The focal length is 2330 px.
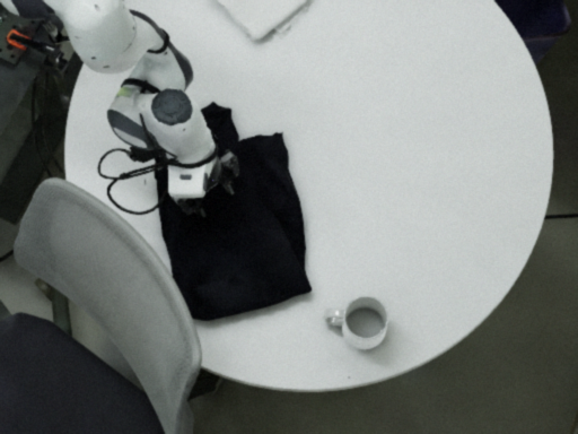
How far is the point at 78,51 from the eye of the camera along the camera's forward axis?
383.5 cm

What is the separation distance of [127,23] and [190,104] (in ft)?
0.788

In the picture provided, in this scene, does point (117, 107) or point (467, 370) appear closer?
point (117, 107)

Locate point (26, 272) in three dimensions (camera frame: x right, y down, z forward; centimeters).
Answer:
(-57.0, 12.1, 506.3)

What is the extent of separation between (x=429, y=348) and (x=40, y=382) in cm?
79.1

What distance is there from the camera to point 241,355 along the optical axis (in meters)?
4.268

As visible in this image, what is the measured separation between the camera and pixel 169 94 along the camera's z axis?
3999mm

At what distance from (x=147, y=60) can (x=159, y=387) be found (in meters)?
0.597

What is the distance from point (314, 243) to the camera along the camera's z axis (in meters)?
4.320

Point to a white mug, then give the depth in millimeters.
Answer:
(362, 323), 4276 millimeters

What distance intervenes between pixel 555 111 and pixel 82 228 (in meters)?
1.454

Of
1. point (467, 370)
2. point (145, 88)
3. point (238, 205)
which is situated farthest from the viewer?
point (467, 370)

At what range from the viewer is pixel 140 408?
4513 mm

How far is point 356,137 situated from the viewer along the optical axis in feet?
14.336

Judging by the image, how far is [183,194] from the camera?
13.413 ft

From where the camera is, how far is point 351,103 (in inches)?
172.66

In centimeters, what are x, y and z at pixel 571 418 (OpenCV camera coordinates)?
(60.5, 43.1, 499.3)

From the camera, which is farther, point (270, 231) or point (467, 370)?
point (467, 370)
